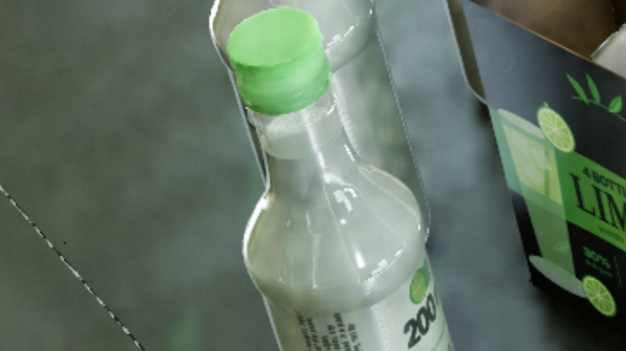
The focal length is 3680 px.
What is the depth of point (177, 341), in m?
1.150
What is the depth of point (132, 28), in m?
1.284
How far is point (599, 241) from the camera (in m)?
1.075
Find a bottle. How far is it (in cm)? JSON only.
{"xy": [332, 274], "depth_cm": 100.0}
